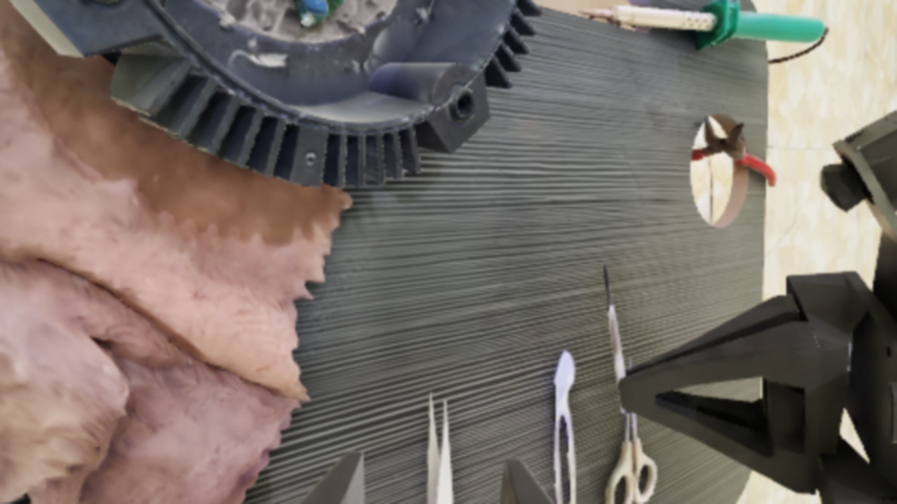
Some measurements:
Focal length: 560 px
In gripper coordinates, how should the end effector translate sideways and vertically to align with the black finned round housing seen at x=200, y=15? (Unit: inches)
Left 2.8 in, then up 3.2 in

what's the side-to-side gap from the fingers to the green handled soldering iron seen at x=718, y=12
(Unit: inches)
Right 6.5 in

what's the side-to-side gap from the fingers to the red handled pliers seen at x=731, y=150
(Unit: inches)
Right 7.8 in

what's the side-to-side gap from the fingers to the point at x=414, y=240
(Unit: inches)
Left 0.6 in

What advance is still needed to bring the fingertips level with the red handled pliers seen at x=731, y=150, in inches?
Roughly 12.5 in

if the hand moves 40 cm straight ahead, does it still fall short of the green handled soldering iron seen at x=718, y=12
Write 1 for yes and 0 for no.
0

